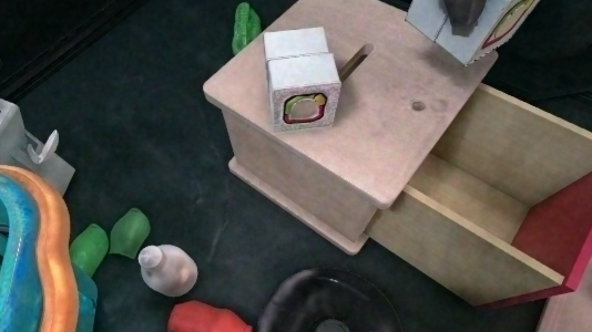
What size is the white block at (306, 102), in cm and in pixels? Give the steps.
Real size ≈ 4.1 cm
Opposite edges: (301, 56), (309, 129)
Apparent size = √((309 - 301)² + (129 - 56)²) = 73 px
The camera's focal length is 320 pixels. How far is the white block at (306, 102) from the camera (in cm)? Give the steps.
Depth = focal length · real size / apparent size = 320 · 4.1 / 73 = 18.0 cm
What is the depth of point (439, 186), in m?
0.283
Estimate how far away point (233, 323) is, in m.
0.236
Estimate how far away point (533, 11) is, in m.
0.290
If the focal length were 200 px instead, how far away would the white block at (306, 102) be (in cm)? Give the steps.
Depth = focal length · real size / apparent size = 200 · 4.1 / 73 = 11.2 cm
